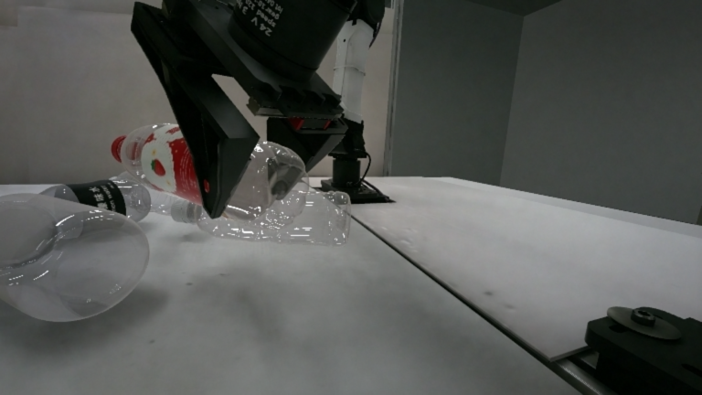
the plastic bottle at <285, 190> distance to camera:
8.1 inches.
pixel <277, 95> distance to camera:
6.0 inches.
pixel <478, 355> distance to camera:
6.8 inches.
